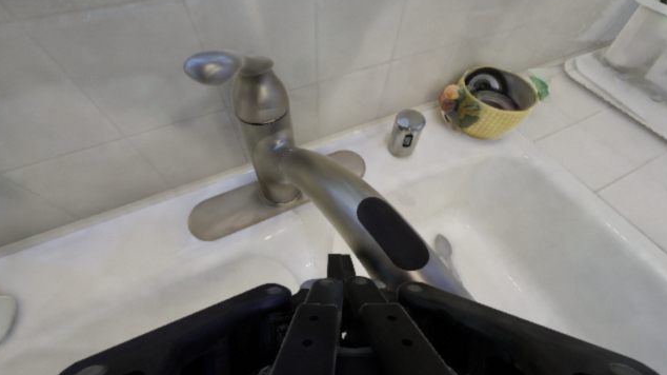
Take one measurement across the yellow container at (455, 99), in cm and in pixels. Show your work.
Real span ~ 19.8 cm
Edge pixels: (438, 103), (551, 103)
Apparent span = 551 - 438 = 113 px
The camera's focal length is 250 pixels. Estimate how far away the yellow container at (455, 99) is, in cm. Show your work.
Distance = focal length * real span / apparent span = 250 * 19.8 / 113 = 43.8 cm
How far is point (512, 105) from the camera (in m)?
0.408
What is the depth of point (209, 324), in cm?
6.9
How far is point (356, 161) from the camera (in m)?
0.386
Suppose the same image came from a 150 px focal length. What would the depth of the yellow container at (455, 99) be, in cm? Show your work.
Distance = focal length * real span / apparent span = 150 * 19.8 / 113 = 26.3 cm
